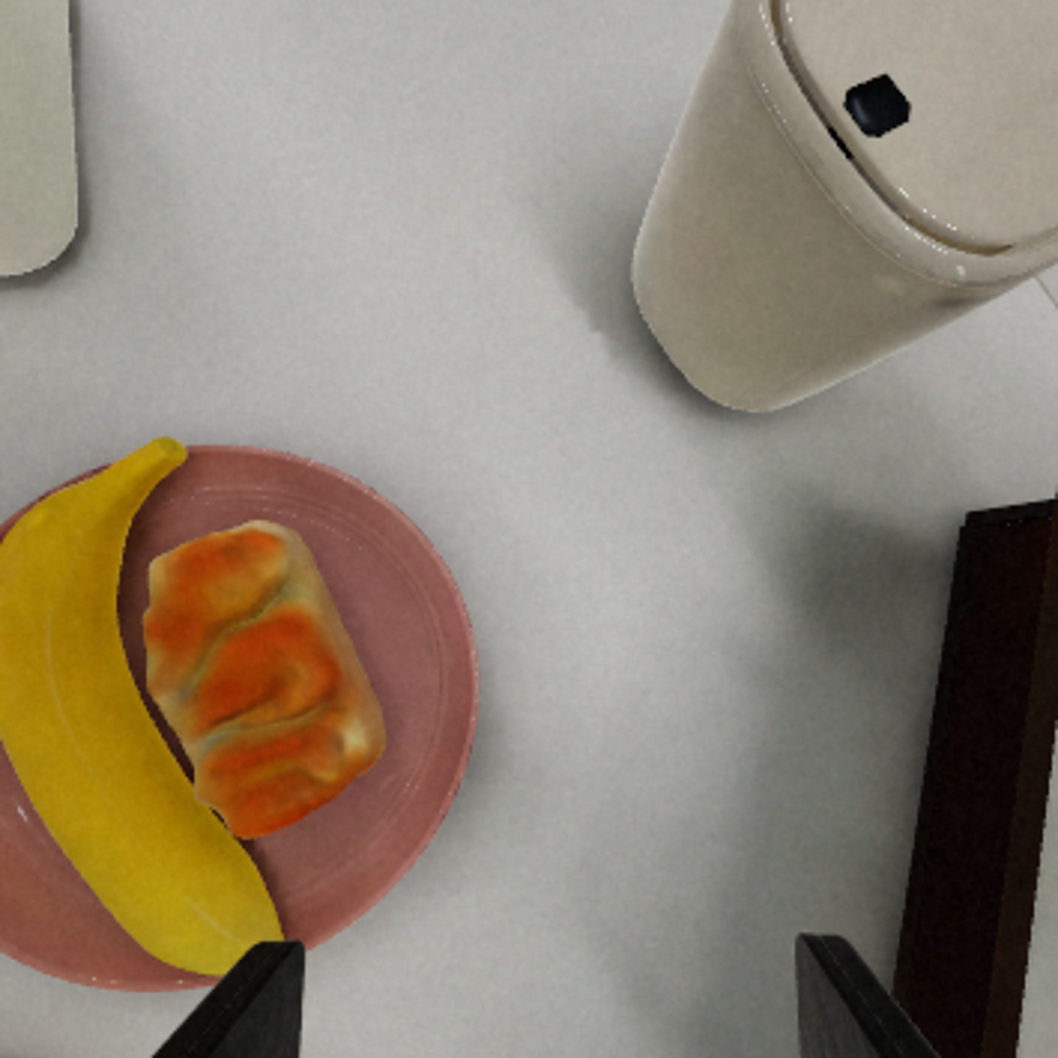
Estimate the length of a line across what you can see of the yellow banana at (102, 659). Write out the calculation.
True size ≈ 16.3 cm
Edges: (68, 487), (164, 962)
Size in pixels = √((164 − 68)² + (962 − 487)²) = 485 px
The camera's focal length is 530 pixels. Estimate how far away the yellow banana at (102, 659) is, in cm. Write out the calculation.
Distance from the camera = focal length × true size ÷ size in pixels = 530 × 16.3 ÷ 485 = 17.8 cm
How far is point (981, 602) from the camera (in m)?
0.273
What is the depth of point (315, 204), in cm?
25.5
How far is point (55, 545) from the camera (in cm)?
18.0
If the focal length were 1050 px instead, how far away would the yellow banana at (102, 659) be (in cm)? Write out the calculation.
Distance from the camera = focal length × true size ÷ size in pixels = 1050 × 16.3 ÷ 485 = 35.3 cm
